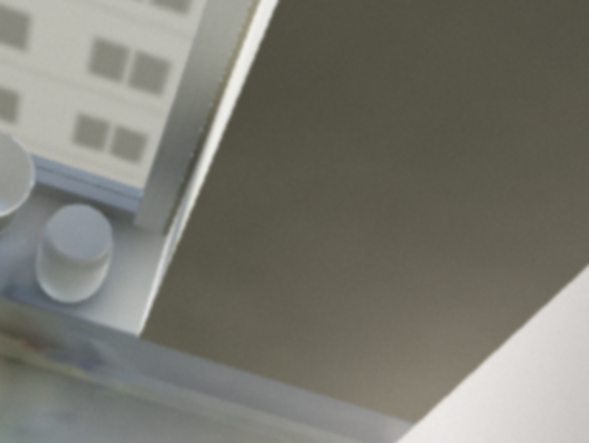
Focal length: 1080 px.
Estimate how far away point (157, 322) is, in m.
1.562
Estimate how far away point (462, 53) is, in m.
1.012
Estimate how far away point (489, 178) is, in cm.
115.3
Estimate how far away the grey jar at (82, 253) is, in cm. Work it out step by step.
True size ≈ 10.3 cm
Opposite edges: (38, 253), (111, 253)
Size in pixels = 111 - 38 = 73 px
Depth = focal length × true size / size in pixels = 1080 × 10.3 / 73 = 152.4 cm
